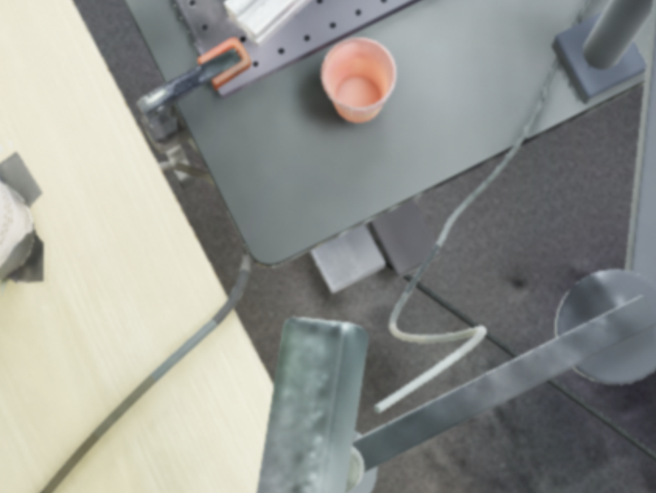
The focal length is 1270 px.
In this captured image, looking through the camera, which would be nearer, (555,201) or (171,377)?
(171,377)

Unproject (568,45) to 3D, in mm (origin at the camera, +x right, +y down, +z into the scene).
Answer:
(208, -174, 1104)

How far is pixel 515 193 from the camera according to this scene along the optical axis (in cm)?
186.4

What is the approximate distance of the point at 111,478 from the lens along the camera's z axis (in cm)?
106.8

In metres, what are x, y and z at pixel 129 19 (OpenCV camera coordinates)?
(-0.300, -0.343, 1.913)

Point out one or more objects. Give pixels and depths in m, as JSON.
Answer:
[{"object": "pinkish-orange cup", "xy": [367, 80], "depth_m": 1.123}, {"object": "black cable", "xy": [109, 417], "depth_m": 1.047}]

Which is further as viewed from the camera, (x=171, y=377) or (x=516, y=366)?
(x=171, y=377)

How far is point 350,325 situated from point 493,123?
1.584 feet

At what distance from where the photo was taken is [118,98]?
111.7 centimetres

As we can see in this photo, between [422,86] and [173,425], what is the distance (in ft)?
1.205

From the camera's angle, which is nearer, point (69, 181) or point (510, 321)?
point (69, 181)

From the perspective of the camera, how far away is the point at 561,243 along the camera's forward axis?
185.2cm

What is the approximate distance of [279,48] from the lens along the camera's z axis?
112.0 centimetres

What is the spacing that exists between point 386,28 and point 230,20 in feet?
0.455

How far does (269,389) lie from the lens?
1.077m

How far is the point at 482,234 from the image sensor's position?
1856 mm

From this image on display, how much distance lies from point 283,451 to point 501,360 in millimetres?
1181

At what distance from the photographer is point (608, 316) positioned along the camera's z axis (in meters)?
0.779
